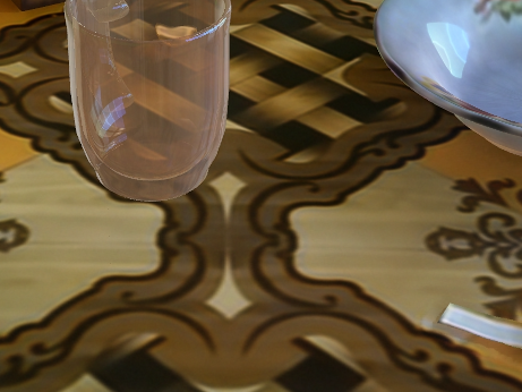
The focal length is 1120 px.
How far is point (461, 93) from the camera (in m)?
0.603
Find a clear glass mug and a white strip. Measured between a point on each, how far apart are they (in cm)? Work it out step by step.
Clear glass mug: pixel (148, 49), depth ≈ 47.7 cm
White strip: pixel (481, 324), depth ≈ 47.3 cm
Gap in the image plane ≈ 18.3 cm
Depth gap = 47.7 - 47.3 = 0.4 cm
Straight-line distance = √(gap in the image plane² + depth gap²) = √(18.3² + 0.4²) = 18.3 cm
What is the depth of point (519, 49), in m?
0.635
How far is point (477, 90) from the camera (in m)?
0.608
